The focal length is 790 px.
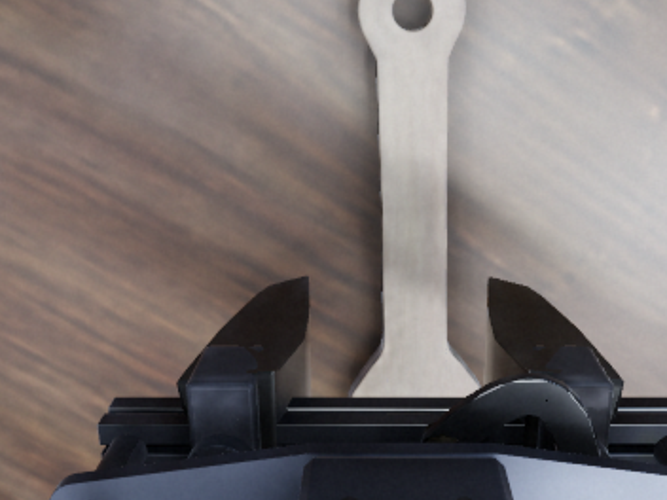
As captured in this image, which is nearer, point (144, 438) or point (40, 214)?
point (144, 438)

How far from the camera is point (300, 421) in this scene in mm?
131

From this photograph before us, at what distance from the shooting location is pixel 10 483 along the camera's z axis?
0.797 feet

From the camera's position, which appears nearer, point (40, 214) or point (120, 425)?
point (120, 425)

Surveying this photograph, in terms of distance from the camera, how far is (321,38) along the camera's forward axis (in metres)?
0.195

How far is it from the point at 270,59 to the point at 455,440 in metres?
0.115

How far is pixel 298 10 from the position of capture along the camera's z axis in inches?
7.60

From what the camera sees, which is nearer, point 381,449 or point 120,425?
point 381,449

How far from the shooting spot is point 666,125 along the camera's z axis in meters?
0.195

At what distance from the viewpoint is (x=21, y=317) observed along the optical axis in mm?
225

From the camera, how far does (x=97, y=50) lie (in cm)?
20.0

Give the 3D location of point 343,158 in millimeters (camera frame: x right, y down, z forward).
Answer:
(3, -24, 204)

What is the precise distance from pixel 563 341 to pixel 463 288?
3.00 inches

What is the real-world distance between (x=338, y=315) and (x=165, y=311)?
4.8 centimetres

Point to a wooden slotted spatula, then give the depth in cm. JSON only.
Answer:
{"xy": [419, 372], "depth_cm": 21.2}

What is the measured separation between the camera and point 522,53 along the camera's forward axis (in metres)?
0.192

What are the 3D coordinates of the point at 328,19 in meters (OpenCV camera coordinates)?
(-0.001, -0.056, 0.193)

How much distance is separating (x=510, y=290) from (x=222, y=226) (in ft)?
0.276
